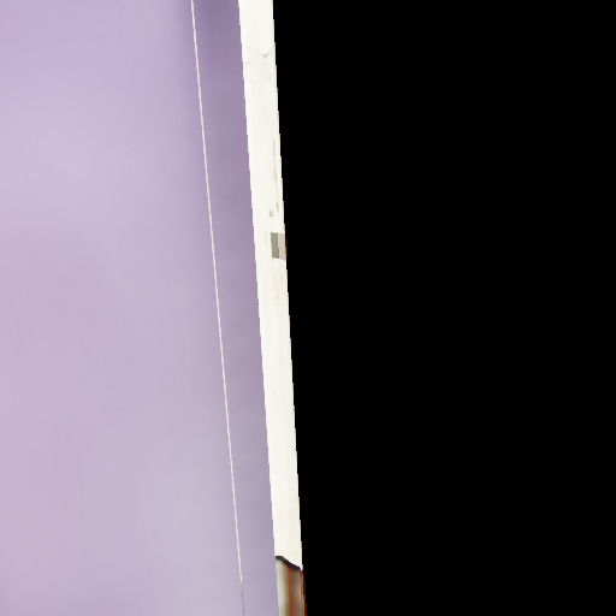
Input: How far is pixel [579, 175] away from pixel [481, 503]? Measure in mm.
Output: 244 millimeters
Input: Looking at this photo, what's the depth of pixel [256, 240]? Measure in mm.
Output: 516 millimeters
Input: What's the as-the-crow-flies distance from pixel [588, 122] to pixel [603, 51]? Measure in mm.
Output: 44 millimeters
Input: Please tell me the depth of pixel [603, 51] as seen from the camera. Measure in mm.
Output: 471 millimeters
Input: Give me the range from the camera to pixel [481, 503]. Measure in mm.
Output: 544 millimeters
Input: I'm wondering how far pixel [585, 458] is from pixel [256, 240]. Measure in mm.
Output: 298 millimeters
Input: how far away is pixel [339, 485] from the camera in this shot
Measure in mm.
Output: 505 millimeters
